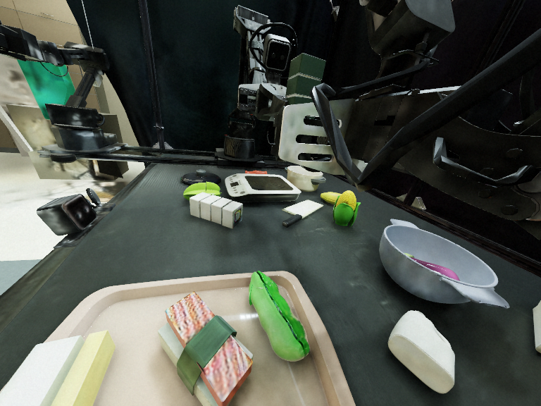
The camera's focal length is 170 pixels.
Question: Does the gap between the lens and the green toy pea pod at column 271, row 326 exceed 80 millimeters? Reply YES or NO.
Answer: YES.

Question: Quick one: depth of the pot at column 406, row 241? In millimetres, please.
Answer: 286 millimeters.

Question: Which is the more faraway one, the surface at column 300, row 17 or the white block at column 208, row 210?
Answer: The surface at column 300, row 17.

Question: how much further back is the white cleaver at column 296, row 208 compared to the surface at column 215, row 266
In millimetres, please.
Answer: 184 millimeters.

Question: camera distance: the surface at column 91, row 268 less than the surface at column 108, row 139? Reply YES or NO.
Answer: YES.

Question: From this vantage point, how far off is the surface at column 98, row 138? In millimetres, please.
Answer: 582 millimeters.

